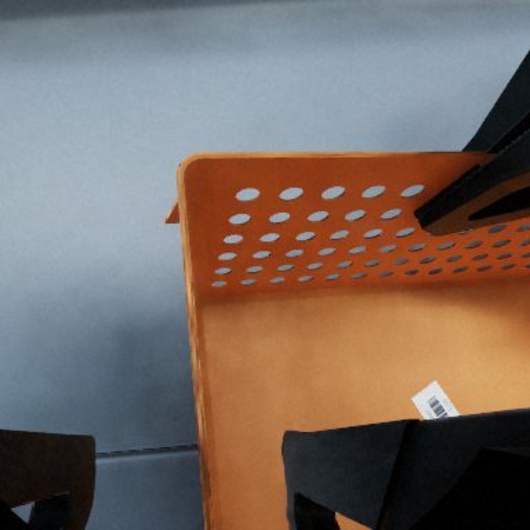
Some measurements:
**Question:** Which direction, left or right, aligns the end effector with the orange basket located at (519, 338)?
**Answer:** right

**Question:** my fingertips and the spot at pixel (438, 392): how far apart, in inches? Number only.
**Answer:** 7.3

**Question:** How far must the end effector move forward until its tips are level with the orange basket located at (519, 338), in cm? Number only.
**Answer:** 15.1

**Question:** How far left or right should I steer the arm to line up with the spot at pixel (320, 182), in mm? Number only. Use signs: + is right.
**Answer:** +40

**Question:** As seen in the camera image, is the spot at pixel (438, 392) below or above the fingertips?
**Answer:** above

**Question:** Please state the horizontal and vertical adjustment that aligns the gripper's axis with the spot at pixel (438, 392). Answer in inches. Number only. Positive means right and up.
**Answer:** [+4.9, -0.9]

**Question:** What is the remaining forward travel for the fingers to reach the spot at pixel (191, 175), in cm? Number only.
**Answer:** 3.0

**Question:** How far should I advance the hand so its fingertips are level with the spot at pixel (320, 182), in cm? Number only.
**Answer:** 4.4

